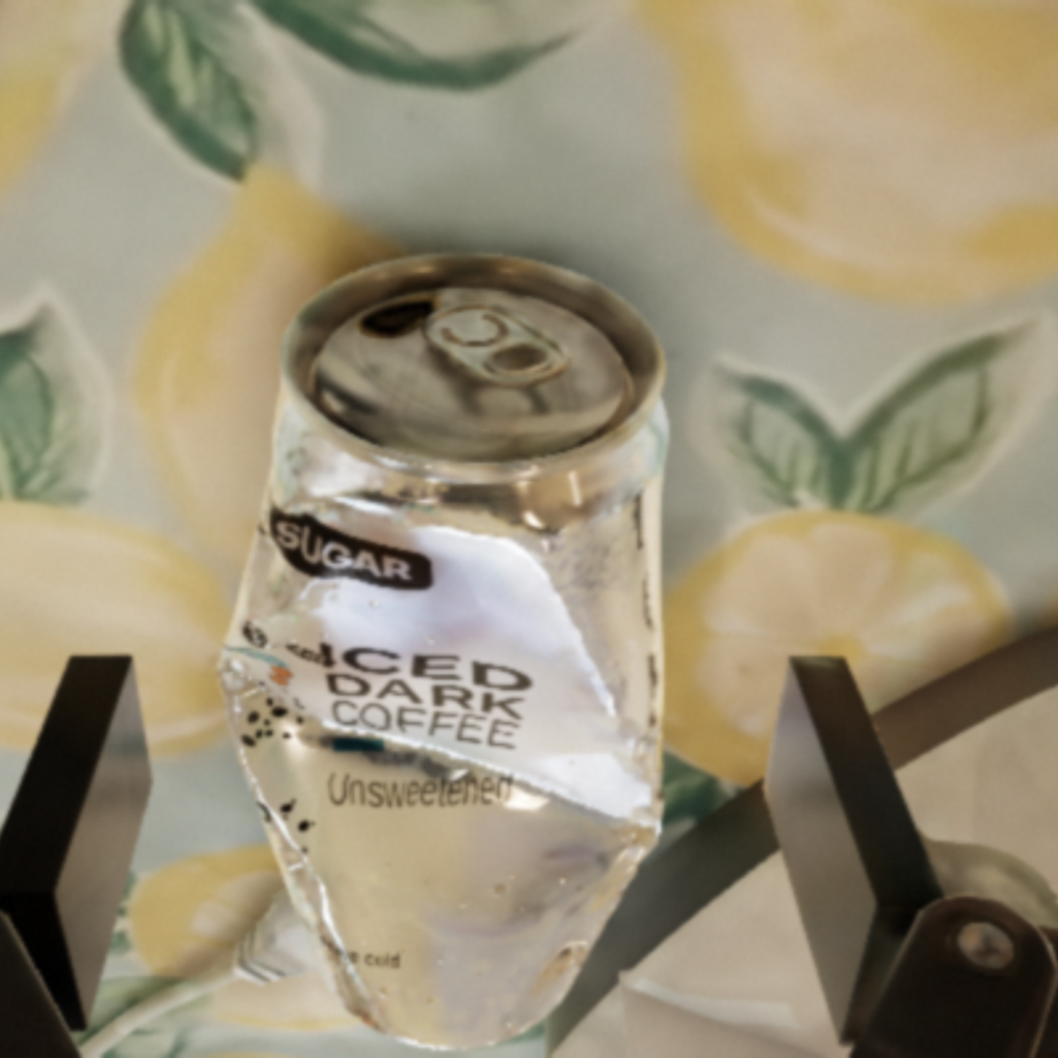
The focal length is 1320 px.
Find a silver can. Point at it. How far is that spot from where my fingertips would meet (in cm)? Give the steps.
Where the fingertips would meet: at (460, 664), depth: about 16.6 cm
Silver can: at (445, 744), depth: about 23.3 cm
Forward = object depth - fingertip depth = 23.3 - 16.6 = 6.7 cm
Right of the fingertips: about -0.2 cm
Down from the fingertips: about 2.1 cm
Straight-line distance = sqrt(forward^2 + right^2 + down^2) = sqrt(6.7^2 + (-0.2)^2 + 2.1^2) = 7.0 cm
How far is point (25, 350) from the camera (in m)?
0.219
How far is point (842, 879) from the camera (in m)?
0.132
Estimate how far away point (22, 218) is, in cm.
20.4
